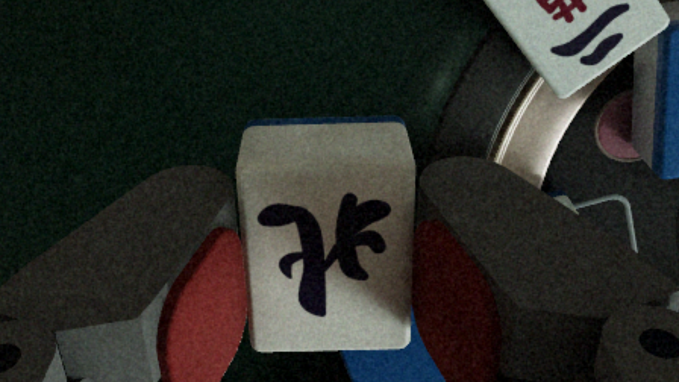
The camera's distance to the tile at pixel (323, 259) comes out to 15 centimetres.
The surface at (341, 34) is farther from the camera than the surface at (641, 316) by 10 centimetres.
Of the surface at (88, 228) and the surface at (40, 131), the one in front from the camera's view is the surface at (88, 228).
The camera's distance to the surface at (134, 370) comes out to 13 centimetres.
